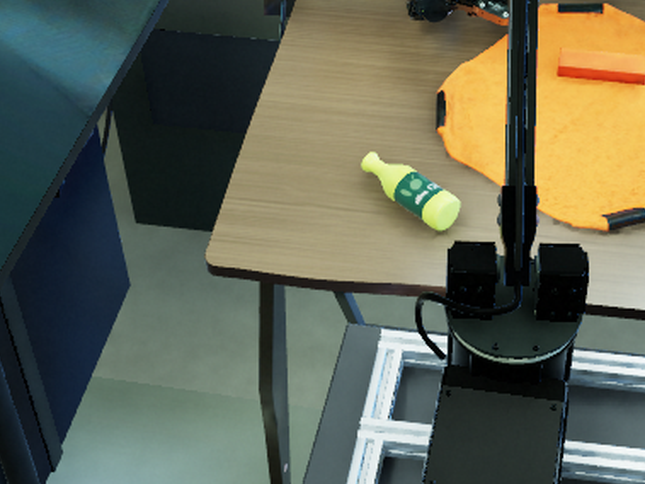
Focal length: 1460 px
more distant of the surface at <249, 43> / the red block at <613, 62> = surface at <249, 43>
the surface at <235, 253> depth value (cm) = 129
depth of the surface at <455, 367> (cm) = 105
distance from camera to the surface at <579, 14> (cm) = 149
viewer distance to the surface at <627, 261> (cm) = 125
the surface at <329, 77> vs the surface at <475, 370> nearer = surface at <475, 370>
